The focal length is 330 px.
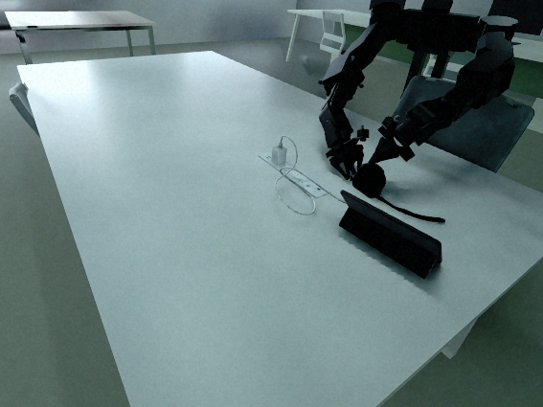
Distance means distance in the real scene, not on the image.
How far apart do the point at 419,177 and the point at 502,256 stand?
0.35 m

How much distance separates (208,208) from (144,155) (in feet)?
1.19

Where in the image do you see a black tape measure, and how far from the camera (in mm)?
(372, 180), 910 mm

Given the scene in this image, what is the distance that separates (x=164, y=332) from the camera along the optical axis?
1.823ft

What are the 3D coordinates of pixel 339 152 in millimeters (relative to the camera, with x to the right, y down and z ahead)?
(211, -158, 1034)

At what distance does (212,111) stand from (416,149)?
2.723 feet

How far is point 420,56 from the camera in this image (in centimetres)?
143.8

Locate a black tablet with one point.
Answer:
[376,223]

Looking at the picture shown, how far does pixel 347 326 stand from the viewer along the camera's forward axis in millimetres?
594

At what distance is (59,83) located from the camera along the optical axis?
1592mm

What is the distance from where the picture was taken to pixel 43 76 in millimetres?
1677

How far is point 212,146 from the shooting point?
1138mm

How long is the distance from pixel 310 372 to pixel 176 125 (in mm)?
1027

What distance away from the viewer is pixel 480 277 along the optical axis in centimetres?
71.7

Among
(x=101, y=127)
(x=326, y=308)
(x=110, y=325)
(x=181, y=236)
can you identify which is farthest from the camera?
(x=101, y=127)

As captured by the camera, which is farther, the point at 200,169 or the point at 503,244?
the point at 200,169

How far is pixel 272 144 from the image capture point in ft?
3.90

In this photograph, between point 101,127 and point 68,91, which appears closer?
point 101,127

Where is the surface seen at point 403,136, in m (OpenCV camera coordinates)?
(0.337, -0.171, 0.854)
